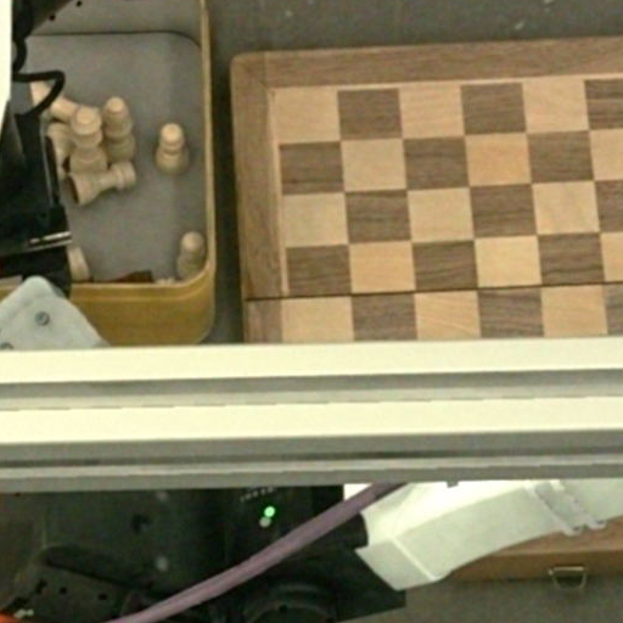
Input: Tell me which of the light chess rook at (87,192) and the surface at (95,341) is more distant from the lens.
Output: the light chess rook at (87,192)
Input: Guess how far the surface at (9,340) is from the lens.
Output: 2.10m
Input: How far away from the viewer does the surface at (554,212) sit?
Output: 2.46m
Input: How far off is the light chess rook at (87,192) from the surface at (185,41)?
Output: 0.11m
